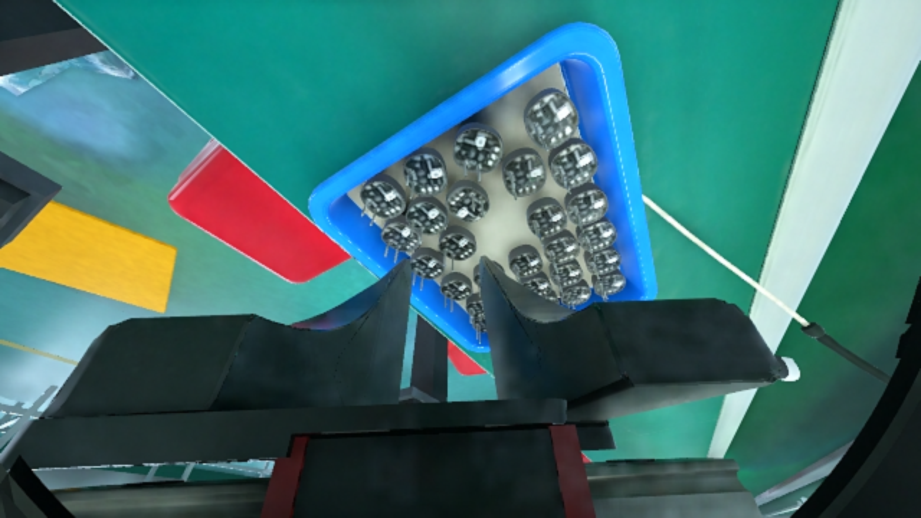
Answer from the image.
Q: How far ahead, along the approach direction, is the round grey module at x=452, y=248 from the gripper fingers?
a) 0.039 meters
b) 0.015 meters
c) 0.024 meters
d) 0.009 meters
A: a
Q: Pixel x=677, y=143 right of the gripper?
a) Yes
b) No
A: a
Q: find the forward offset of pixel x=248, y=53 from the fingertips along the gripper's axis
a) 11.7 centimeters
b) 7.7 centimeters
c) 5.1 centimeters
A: b
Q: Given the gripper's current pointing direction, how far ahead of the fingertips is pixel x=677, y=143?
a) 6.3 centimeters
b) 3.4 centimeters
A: a
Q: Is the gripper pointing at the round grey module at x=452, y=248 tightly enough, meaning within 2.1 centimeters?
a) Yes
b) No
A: b
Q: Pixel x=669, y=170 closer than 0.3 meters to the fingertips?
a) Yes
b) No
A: a
